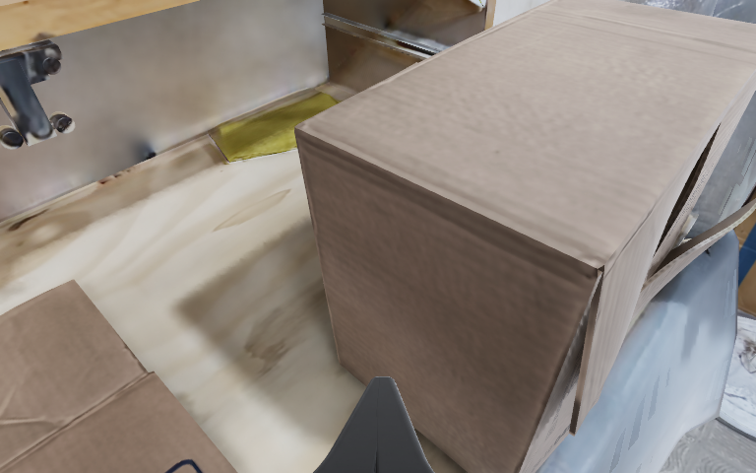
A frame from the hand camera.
Seen from the gripper's frame, the fingertips reach the black metal hardware located at 26,103 by moving 199 millimetres to the left, 31 millimetres up and 172 millimetres forward.
Only counting the approach direction, the brown cardboard box located at 535,199 is forward of the fingertip plane by 102 millimetres.
If you compare point 594,188 and point 567,285, the one nearest the gripper jaws is point 567,285.
Relative to where the gripper currently aims, the brown cardboard box located at 535,199 lies 58 millimetres to the right and 8 millimetres up.
Point 40,431 lies ahead of the gripper tips, along the gripper axis, by 148 millimetres.
To point right at point 40,431, I need to shift 246 millimetres to the left and 191 millimetres down.
